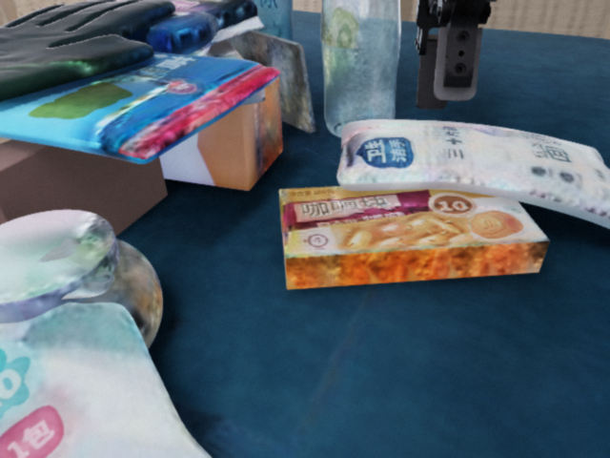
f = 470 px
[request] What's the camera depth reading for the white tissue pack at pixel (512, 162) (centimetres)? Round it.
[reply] 28 centimeters or so.
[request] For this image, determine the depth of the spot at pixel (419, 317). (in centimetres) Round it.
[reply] The camera is 25 centimeters from the spot at pixel (419, 317).
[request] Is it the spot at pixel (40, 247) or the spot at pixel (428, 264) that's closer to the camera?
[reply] Going with the spot at pixel (40, 247).
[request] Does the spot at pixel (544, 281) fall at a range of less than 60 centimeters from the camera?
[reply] yes
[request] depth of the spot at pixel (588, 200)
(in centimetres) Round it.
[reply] Estimated at 27 centimeters.
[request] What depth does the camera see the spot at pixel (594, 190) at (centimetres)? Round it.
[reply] Looks like 28 centimeters.
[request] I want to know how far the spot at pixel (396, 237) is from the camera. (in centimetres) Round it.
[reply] Close to 27 centimeters.
